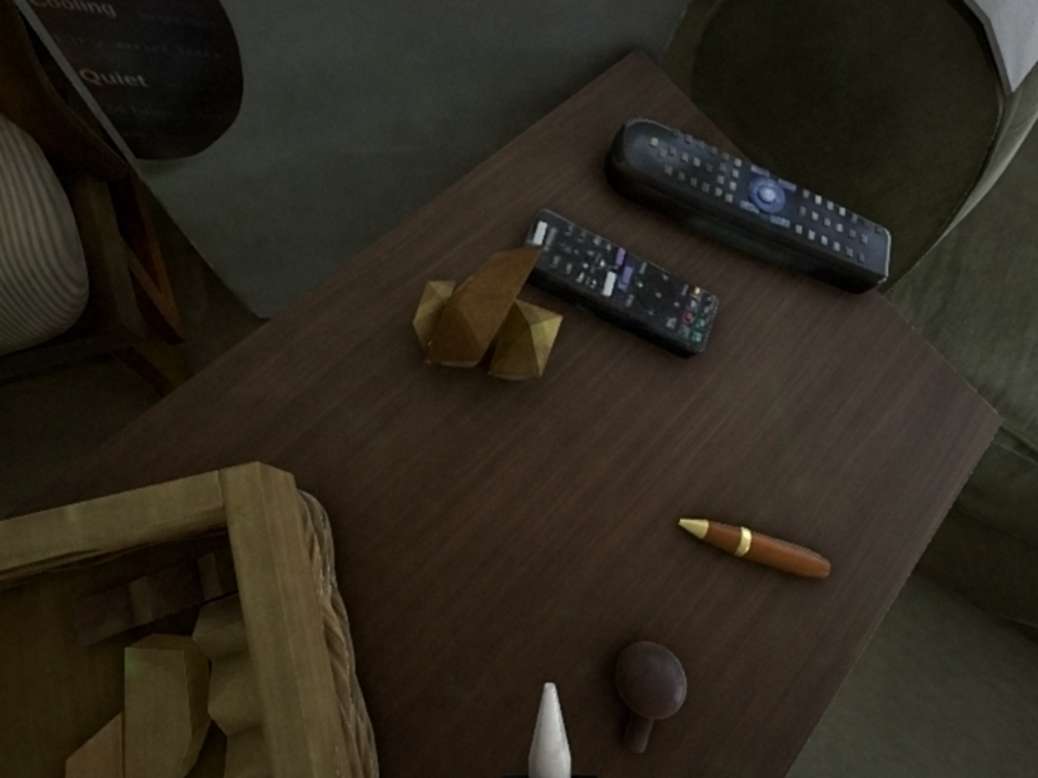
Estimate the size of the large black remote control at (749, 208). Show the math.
True size ~ 21.4 cm
Opposite edges: (609, 145), (887, 270)
Size in the image = sqrt((887 - 609)**2 + (270 - 145)**2) = 305 px
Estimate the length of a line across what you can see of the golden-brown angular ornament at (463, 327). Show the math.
True size ~ 6.8 cm
Opposite edges: (419, 337), (544, 309)
Size in the image = sqrt((544 - 419)**2 + (337 - 309)**2) = 128 px
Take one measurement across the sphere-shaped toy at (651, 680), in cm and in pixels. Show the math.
True size ~ 4.4 cm
Opposite edges: (651, 641), (651, 729)
Size in the image = 729 - 641 = 88 px
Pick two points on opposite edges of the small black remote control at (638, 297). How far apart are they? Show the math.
True size ~ 12.8 cm
Opposite edges: (525, 241), (708, 332)
Size in the image = sqrt((708 - 525)**2 + (332 - 241)**2) = 204 px
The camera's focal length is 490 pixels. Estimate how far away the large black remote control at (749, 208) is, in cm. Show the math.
Depth = focal length * true size / size in the image = 490 * 21.4 / 305 = 34.4 cm
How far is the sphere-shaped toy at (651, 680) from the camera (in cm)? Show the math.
Depth = focal length * true size / size in the image = 490 * 4.4 / 88 = 24.5 cm
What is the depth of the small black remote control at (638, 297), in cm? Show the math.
Depth = focal length * true size / size in the image = 490 * 12.8 / 204 = 30.7 cm
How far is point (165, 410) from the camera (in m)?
0.256
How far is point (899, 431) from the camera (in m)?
0.344
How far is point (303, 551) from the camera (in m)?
0.178
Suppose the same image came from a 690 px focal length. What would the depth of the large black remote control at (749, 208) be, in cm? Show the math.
Depth = focal length * true size / size in the image = 690 * 21.4 / 305 = 48.4 cm
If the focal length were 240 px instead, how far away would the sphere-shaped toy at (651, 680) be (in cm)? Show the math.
Depth = focal length * true size / size in the image = 240 * 4.4 / 88 = 12.0 cm
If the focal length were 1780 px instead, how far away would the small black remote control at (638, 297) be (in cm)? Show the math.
Depth = focal length * true size / size in the image = 1780 * 12.8 / 204 = 111.7 cm
